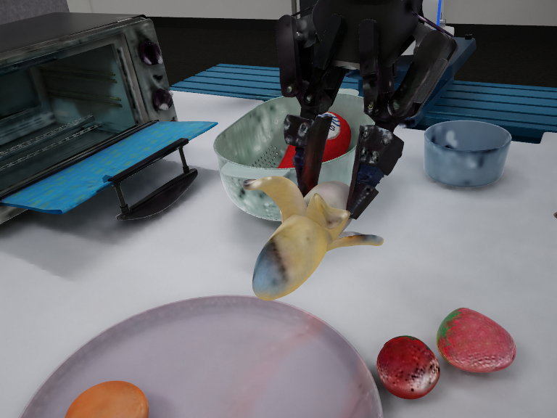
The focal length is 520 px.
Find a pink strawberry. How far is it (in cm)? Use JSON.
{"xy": [455, 340], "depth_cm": 40.2}
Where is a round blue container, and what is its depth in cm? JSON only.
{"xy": [445, 163], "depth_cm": 67.5}
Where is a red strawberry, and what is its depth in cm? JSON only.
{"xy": [414, 376], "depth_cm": 38.4}
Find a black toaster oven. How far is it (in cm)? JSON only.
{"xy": [60, 85], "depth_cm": 89.8}
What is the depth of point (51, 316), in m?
0.52
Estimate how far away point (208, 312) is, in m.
0.50
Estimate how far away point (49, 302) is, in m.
0.54
